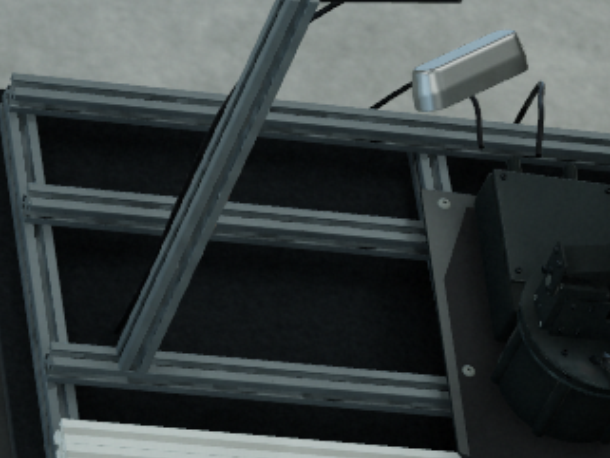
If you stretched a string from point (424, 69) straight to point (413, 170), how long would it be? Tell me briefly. The distance separating point (424, 69) and point (413, 170) is roughly 0.49 meters.
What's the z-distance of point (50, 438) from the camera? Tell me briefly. Point (50, 438) has a depth from the camera of 4.60 meters.
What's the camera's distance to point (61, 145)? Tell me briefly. The distance between the lens and point (61, 145) is 4.77 meters.
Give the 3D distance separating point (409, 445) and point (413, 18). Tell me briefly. The direct distance between point (409, 445) and point (413, 18) works out to 1.19 meters.
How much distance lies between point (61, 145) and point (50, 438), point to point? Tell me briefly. The distance from point (61, 145) to point (50, 438) is 0.25 meters.
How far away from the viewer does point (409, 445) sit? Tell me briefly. The distance from the camera to point (409, 445) is 4.69 meters.
